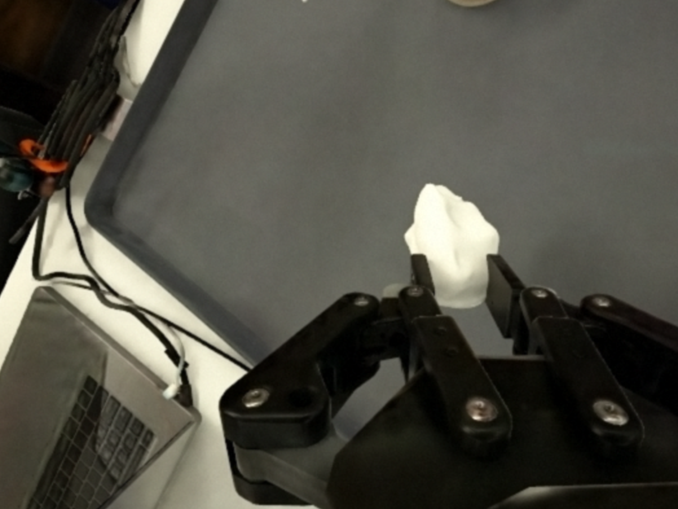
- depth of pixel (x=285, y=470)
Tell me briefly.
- Around 3.1 in.
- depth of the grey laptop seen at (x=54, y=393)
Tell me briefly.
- Around 18.0 in.
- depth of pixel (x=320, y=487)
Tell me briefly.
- Around 2.9 in.
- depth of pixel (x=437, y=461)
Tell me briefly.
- Around 2.6 in.
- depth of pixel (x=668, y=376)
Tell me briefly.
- Around 3.7 in.
